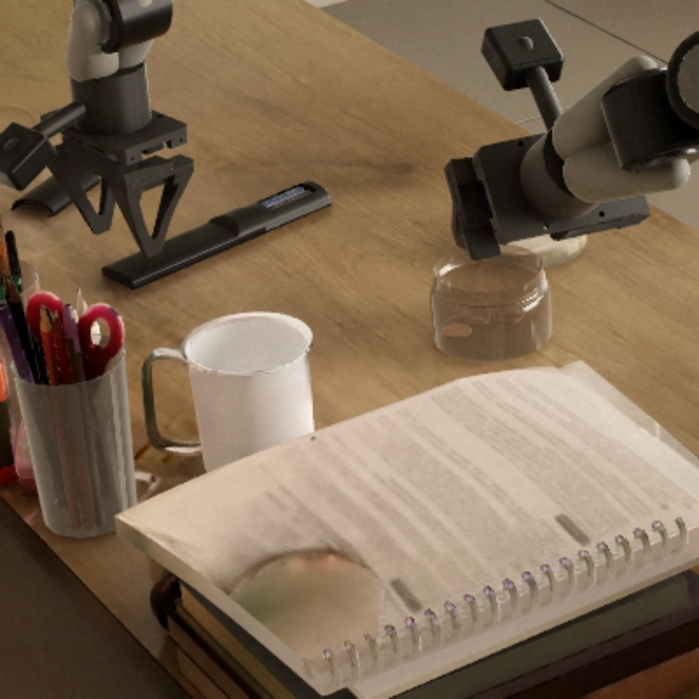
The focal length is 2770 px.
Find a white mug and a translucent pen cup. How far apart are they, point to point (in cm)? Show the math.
White mug: pixel (240, 387), depth ≈ 178.4 cm
Translucent pen cup: pixel (76, 504), depth ≈ 177.8 cm
Difference across the image ≈ 12.9 cm
Depth difference = 178.4 - 177.8 = 0.6 cm
Straight-line distance = √(difference across the image² + depth difference²) = √(12.9² + 0.6²) = 12.9 cm
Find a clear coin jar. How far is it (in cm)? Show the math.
Position in the image: (481, 301)
Edges: (429, 302), (550, 302)
Apparent size = 550 - 429 = 121 px
Actual size ≈ 8.6 cm
Distance from the camera = focal length × actual size / apparent size = 2770 × 8.6 / 121 = 196.9 cm
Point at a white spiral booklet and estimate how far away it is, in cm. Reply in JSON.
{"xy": [465, 477], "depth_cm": 165.4}
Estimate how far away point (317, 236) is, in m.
2.176
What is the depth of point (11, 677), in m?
2.120
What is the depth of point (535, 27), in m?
1.812
